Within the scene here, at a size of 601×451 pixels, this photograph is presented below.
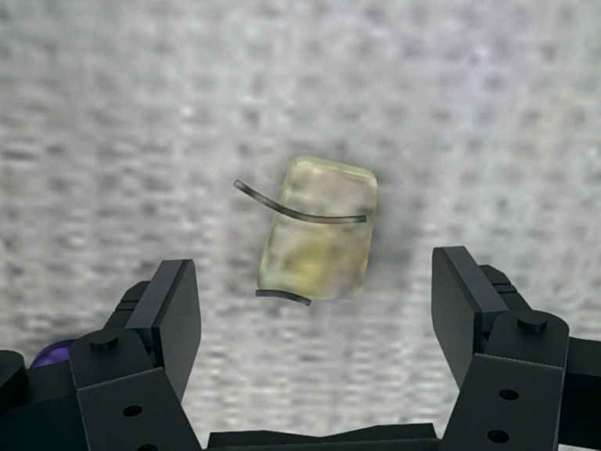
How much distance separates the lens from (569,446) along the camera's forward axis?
0.210m

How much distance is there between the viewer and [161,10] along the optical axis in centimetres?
14.2

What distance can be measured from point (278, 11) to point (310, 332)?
0.286 feet

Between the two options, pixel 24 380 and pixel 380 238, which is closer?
pixel 24 380

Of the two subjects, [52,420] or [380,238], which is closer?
[52,420]

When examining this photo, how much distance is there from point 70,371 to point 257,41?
0.081 m

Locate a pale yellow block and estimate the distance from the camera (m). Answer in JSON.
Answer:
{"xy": [342, 213], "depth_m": 0.158}

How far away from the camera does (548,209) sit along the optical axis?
17.1 cm

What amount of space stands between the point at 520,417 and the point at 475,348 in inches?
1.66

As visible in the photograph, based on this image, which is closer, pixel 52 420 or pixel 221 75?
pixel 52 420

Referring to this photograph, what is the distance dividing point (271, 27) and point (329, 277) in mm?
63

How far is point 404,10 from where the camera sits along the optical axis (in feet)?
0.479

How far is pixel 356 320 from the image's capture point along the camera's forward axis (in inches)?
7.17

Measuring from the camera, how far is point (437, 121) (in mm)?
158

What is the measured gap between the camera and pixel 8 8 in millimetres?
140

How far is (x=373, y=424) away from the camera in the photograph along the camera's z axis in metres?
0.200

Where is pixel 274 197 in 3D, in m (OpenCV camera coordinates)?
(-0.007, -0.007, 0.164)

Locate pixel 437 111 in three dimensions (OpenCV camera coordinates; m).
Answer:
(0.033, -0.028, 0.157)
